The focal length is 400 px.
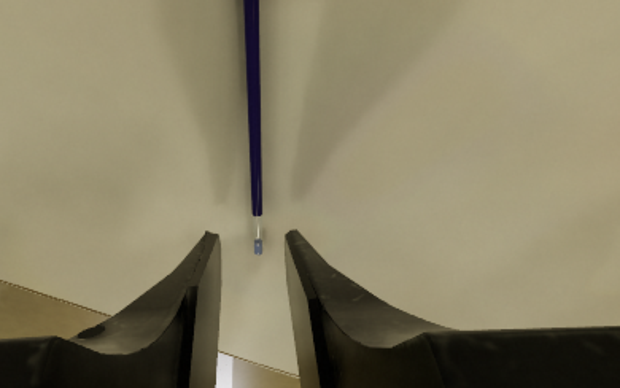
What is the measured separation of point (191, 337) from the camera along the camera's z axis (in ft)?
0.272

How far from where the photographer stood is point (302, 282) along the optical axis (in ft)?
0.318

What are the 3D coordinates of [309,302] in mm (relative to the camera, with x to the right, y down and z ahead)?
(-1, 24, 88)

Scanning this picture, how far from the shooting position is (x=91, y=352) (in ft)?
0.124

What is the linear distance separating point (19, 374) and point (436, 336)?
0.033m

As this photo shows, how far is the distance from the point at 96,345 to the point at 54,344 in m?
0.033

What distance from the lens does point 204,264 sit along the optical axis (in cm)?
10.5

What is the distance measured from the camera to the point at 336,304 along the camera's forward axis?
84 millimetres

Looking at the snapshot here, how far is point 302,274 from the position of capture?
0.333 feet

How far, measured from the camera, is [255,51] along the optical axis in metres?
0.109

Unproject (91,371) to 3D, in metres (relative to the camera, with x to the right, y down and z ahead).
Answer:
(-0.022, 0.018, 0.038)

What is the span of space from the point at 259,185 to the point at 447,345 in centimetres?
11.1

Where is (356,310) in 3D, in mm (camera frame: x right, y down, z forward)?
(8, 23, 80)

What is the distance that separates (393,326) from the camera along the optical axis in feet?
0.228

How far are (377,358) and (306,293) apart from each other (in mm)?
43

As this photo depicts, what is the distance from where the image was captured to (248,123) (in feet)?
0.409
